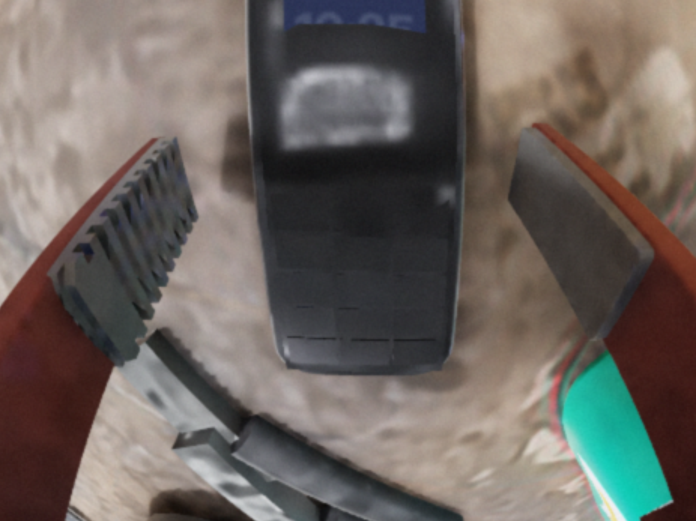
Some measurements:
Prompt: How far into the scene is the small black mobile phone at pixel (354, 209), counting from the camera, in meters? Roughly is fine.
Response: About 0.08 meters.

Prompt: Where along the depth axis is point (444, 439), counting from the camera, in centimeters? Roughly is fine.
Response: About 12 centimeters.

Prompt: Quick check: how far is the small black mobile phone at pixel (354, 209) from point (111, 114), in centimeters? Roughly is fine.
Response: About 7 centimeters.

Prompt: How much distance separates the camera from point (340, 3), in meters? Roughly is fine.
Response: About 0.06 meters.

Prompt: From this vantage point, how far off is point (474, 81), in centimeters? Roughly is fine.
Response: About 8 centimeters.

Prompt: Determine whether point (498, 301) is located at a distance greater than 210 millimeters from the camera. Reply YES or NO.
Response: NO.

